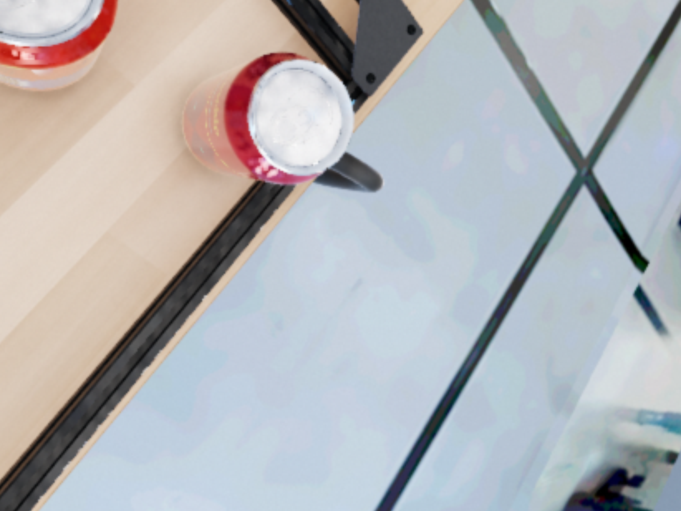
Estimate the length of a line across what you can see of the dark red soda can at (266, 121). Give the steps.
Actual size: about 6.3 cm
Endpoints: (257, 180), (279, 51)
Apparent size = sqrt((279 - 257)^2 + (180 - 51)^2) = 131 px
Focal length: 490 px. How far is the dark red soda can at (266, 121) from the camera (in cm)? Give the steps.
Depth = focal length * actual size / apparent size = 490 * 6.3 / 131 = 23.6 cm
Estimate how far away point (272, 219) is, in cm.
35.9
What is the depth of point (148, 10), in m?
0.300
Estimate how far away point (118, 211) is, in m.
0.303
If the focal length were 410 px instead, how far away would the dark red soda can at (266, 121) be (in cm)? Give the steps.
Depth = focal length * actual size / apparent size = 410 * 6.3 / 131 = 19.7 cm
